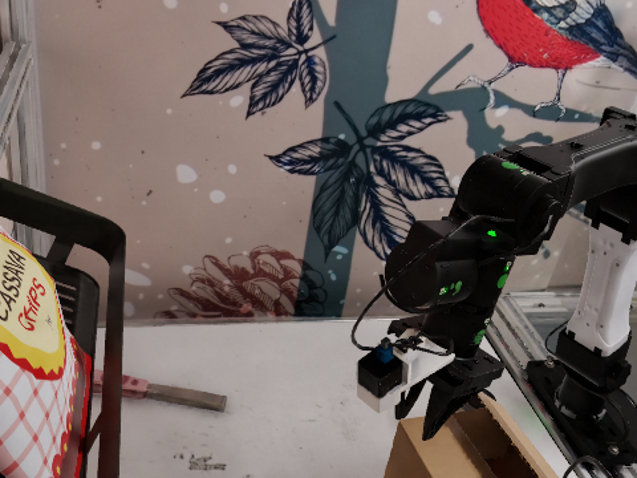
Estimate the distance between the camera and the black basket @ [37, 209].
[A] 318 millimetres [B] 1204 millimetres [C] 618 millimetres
C

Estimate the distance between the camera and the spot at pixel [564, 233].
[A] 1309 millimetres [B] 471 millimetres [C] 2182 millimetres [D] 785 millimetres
A

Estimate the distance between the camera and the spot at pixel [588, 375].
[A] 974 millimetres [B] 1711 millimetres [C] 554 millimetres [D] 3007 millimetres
A

